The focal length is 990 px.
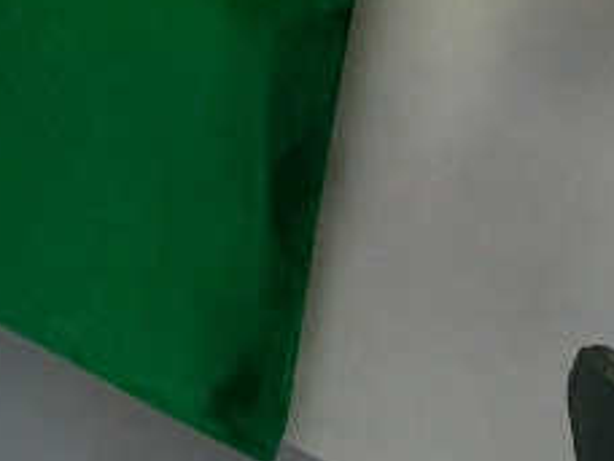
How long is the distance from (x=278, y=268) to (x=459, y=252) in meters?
0.046

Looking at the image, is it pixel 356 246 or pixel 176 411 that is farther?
pixel 176 411

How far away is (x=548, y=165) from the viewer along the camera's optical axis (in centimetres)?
20.1

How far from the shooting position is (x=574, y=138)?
0.635 feet

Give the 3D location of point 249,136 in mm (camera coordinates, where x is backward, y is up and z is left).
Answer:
(-219, 21, 13)

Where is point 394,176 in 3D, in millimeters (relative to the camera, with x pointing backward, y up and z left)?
(-220, 12, -19)

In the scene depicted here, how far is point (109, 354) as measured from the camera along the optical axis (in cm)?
31.0

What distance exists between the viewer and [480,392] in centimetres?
25.9

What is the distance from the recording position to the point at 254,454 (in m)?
0.314

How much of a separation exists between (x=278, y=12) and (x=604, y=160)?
70mm

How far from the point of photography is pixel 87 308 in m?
0.297

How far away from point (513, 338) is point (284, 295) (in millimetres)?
58

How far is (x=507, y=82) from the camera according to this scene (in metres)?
0.191

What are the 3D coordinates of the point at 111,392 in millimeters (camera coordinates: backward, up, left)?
(-365, -59, 72)

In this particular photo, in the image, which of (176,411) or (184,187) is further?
(176,411)

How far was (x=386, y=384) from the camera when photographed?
0.898 ft

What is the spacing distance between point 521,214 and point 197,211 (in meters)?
0.079

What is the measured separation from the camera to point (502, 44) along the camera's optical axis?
186 mm

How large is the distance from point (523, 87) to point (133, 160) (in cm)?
9.9

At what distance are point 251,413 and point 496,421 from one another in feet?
0.246
